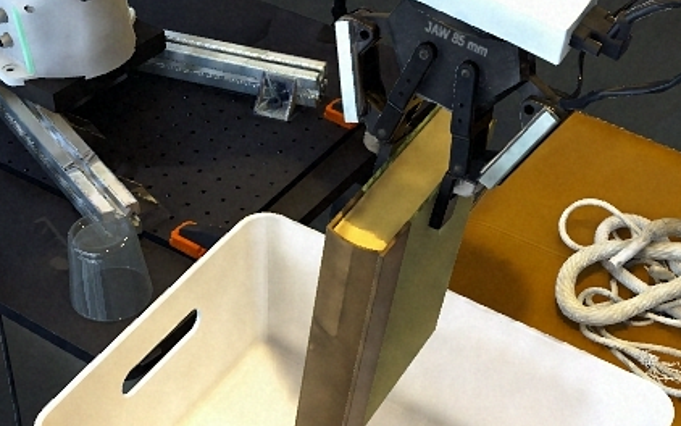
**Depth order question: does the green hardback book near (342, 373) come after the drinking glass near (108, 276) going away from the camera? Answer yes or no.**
no

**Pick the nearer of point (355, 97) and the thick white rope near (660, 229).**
point (355, 97)

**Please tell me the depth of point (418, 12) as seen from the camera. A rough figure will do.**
60 cm

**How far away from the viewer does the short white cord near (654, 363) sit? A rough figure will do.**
106 cm

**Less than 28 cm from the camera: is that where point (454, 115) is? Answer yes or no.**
no

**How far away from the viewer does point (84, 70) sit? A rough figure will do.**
122 cm

